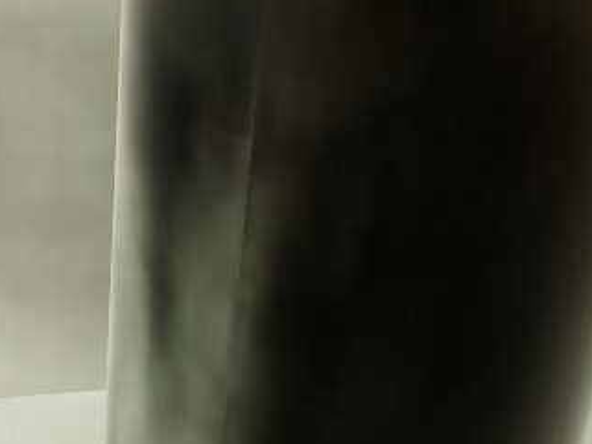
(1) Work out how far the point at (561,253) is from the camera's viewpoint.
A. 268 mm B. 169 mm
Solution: B
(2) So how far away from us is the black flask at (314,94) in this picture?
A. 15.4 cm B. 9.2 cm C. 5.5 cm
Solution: A
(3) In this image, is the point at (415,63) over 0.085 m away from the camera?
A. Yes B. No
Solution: A
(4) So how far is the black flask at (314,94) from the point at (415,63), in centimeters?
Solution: 1.1 cm
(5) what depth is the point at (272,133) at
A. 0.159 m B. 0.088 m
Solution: A
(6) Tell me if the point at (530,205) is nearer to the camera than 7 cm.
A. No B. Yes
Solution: A
